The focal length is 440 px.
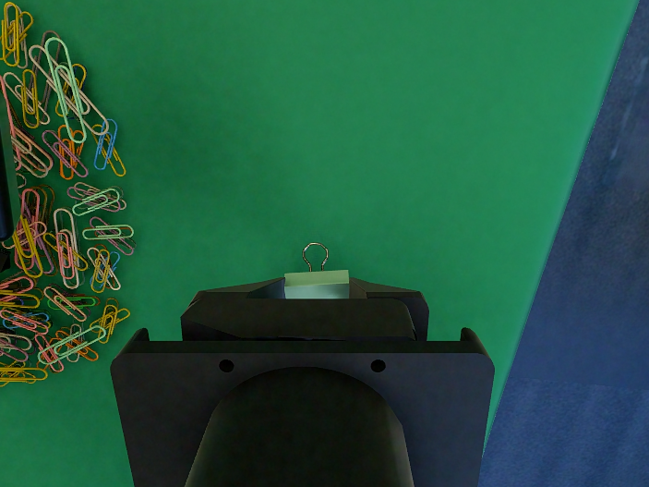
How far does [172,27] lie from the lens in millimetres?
206

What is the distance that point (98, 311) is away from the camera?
0.861ft

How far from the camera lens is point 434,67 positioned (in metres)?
0.21

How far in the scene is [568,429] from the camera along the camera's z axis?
1247mm

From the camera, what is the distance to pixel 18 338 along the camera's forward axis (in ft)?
0.88

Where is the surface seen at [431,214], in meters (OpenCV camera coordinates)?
(0.059, -0.016, 0.237)

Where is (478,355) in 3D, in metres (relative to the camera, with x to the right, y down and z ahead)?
(0.040, 0.029, 0.114)

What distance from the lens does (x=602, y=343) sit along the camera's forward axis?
1142 mm

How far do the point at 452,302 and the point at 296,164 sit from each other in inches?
4.75

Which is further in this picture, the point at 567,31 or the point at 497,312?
the point at 497,312

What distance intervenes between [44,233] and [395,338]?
215mm

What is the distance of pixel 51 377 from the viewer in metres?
0.28

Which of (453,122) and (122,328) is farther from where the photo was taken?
(122,328)

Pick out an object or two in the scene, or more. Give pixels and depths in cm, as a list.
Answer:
- large yellow paper clip [24,221]: 23.1 cm

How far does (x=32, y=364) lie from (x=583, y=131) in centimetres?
34.4

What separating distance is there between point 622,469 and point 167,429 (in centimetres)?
162.9

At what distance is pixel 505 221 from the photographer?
237 millimetres

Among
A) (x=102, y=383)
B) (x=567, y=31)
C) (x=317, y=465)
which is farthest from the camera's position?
(x=102, y=383)
